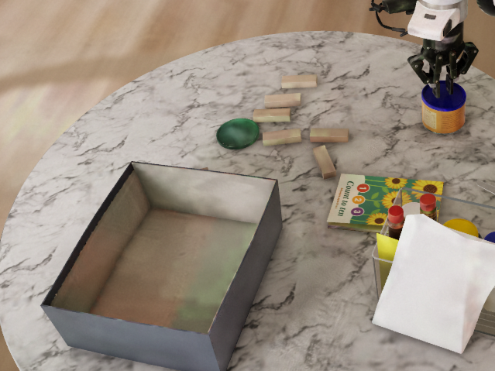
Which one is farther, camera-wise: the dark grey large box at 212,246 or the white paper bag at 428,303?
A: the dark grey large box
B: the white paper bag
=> A
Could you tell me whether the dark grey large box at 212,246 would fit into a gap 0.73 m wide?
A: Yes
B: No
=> A
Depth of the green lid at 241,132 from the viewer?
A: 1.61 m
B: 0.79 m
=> A
